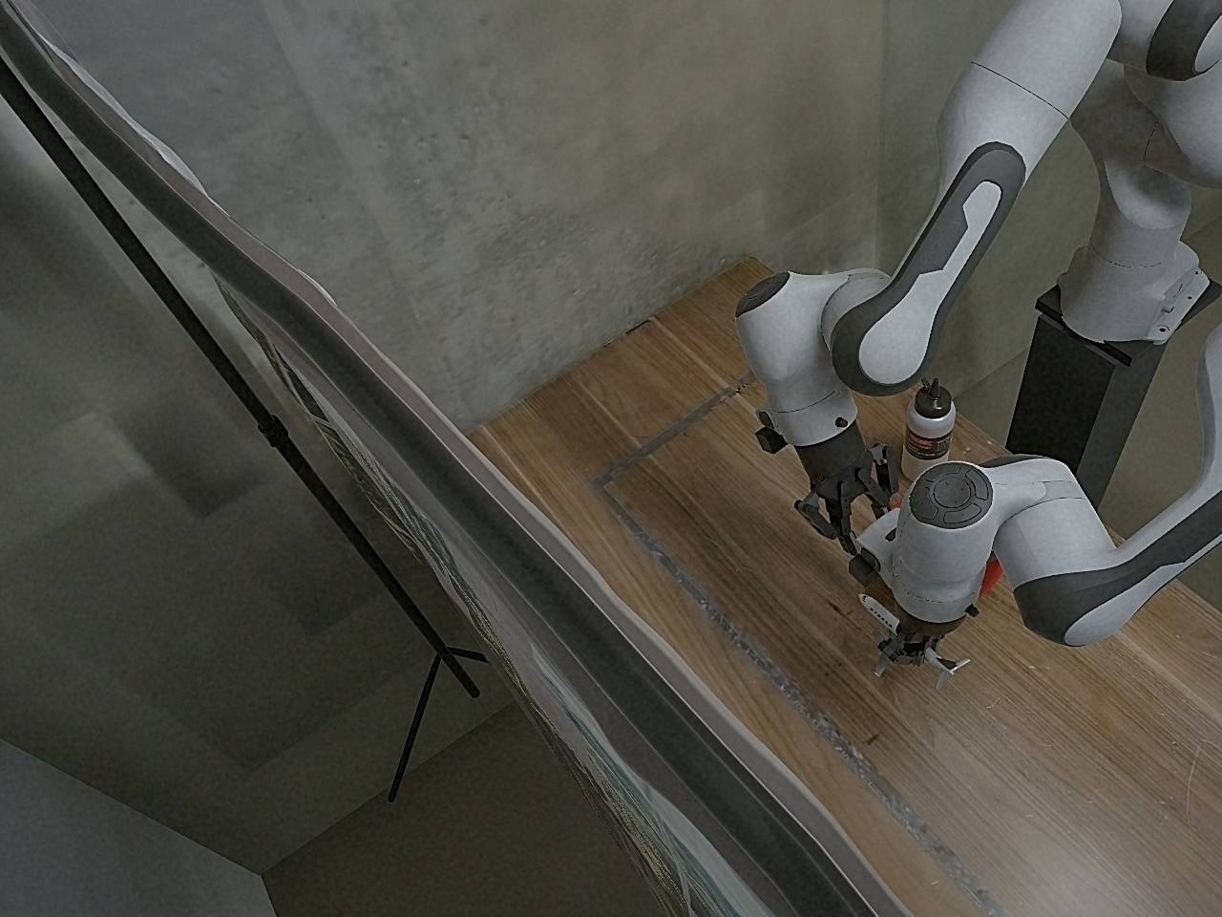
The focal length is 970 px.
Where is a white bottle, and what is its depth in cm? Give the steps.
Location: (933, 444)
Edge pixels: (904, 437), (950, 443)
Apparent span = √((950 - 904)² + (443 - 437)²) = 46 px
Actual span ≈ 6.1 cm
Distance = focal length · actual span / apparent span = 970 · 6.1 / 46 = 128.6 cm
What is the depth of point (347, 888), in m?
2.051
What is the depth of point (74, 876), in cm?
141.5
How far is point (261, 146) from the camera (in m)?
1.108
